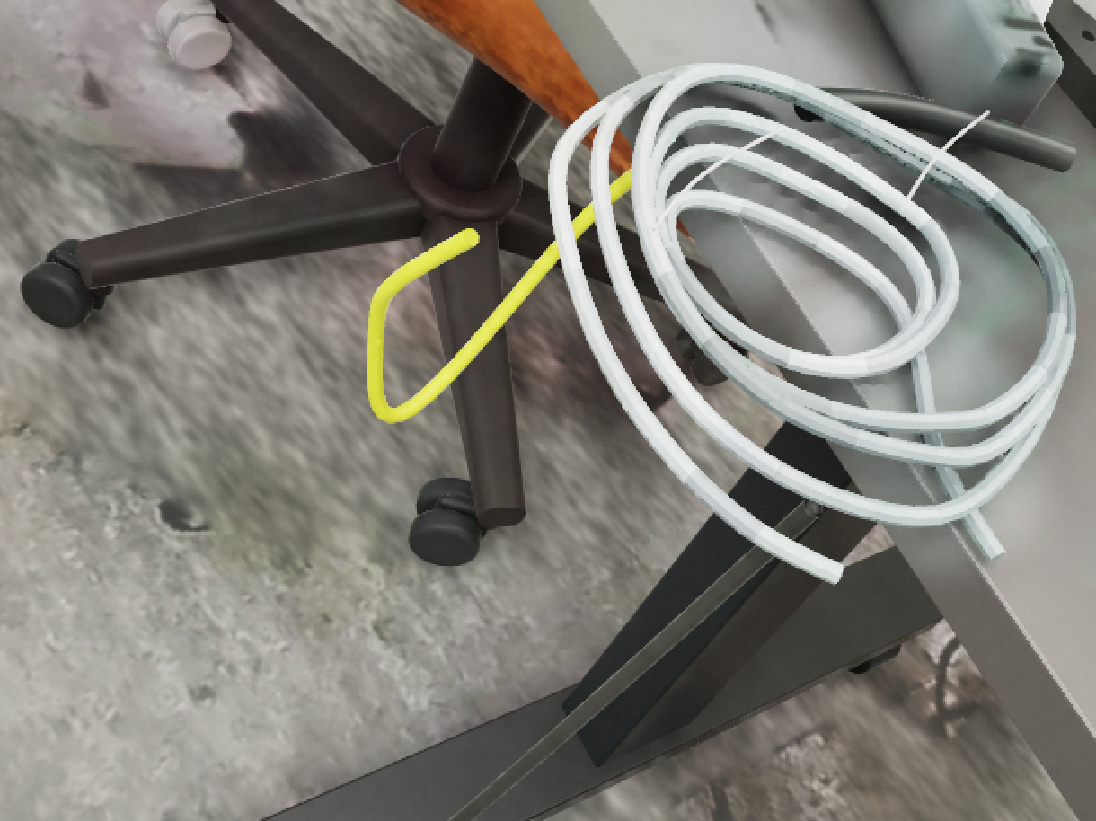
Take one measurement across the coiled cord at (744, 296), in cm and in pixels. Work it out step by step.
Actual size ≈ 13.1 cm
Edge pixels: (549, 199), (1036, 442)
Apparent size = √((1036 − 549)² + (442 − 199)²) = 544 px
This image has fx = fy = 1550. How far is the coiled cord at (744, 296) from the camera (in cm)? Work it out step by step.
Distance from the camera = focal length × actual size ÷ apparent size = 1550 × 13.1 ÷ 544 = 37.3 cm
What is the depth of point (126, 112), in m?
1.336
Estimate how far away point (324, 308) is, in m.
1.290
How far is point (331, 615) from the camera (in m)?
1.119
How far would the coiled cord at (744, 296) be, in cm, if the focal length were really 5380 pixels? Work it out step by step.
Distance from the camera = focal length × actual size ÷ apparent size = 5380 × 13.1 ÷ 544 = 129.6 cm
